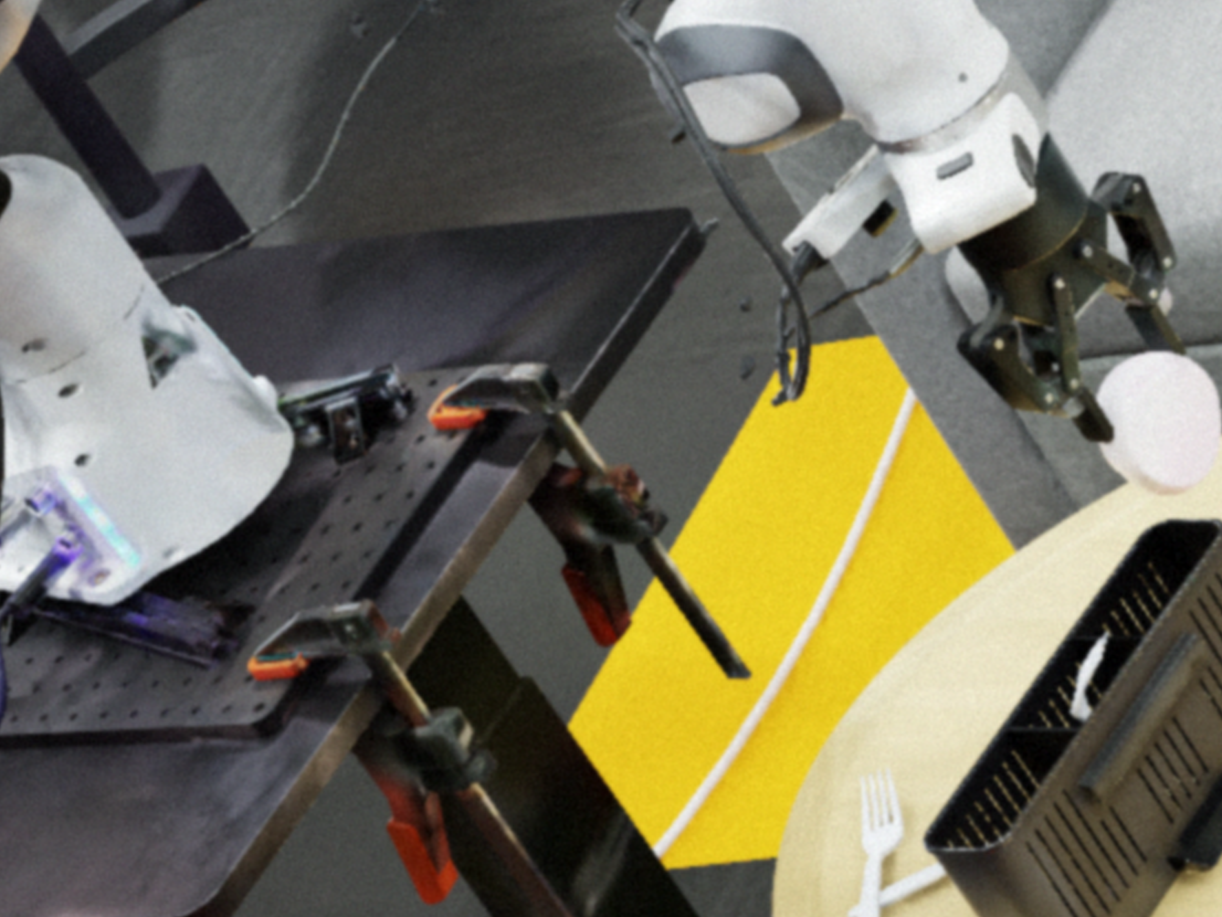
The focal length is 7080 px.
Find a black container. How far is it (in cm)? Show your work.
Location: (1136, 728)
Opposite edges: (1032, 681), (1192, 796)
Span in pixels = sqrt((1192 - 1032)^2 + (796 - 681)^2) = 197 px
Real span ≈ 10.8 cm
Depth = focal length * real span / span in pixels = 7080 * 10.8 / 197 = 388.1 cm
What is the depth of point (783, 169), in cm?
475.4
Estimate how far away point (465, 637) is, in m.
4.191
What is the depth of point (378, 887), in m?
5.348
